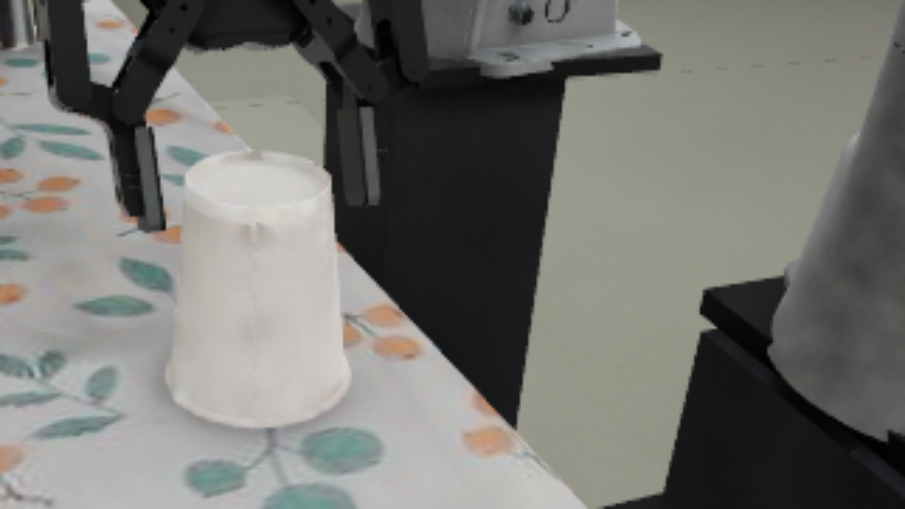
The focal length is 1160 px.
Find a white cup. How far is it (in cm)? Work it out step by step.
Location: (276, 369)
Edge pixels: (258, 152), (258, 427)
Apparent span = 427 - 152 = 275 px
True span: about 10.8 cm
Depth = focal length * true span / apparent span = 1160 * 10.8 / 275 = 45.6 cm
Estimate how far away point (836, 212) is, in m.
0.479
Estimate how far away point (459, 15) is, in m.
0.814
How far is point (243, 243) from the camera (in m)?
0.413
